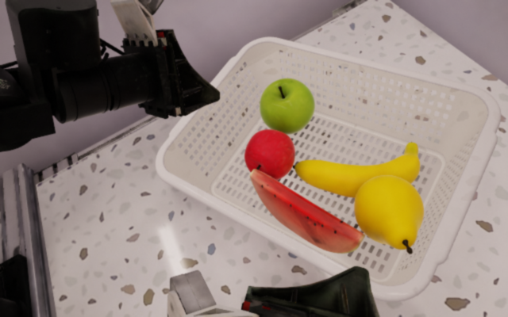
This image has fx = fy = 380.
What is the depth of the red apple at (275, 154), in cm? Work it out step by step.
Actual span ≈ 6.6 cm
Opposite edges: (246, 145), (294, 160)
Span in the image = √((294 - 246)² + (160 - 145)²) = 50 px
Distance from the camera = focal length × actual span / span in the image = 380 × 6.6 / 50 = 50.2 cm
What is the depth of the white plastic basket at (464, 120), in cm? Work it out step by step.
Actual span ≈ 34.9 cm
Opposite edges: (213, 79), (465, 214)
Span in the image = √((465 - 213)² + (214 - 79)²) = 286 px
Distance from the camera = focal length × actual span / span in the image = 380 × 34.9 / 286 = 46.4 cm
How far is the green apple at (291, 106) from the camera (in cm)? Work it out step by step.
Actual span ≈ 7.8 cm
Opposite edges: (261, 97), (313, 114)
Span in the image = √((313 - 261)² + (114 - 97)²) = 55 px
Distance from the camera = focal length × actual span / span in the image = 380 × 7.8 / 55 = 53.9 cm
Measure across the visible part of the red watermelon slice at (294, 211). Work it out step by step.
Actual span ≈ 14.2 cm
Opposite edges: (254, 187), (355, 249)
Span in the image = √((355 - 254)² + (249 - 187)²) = 119 px
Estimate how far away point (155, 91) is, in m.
0.437
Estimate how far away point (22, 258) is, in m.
0.571
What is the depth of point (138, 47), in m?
0.437
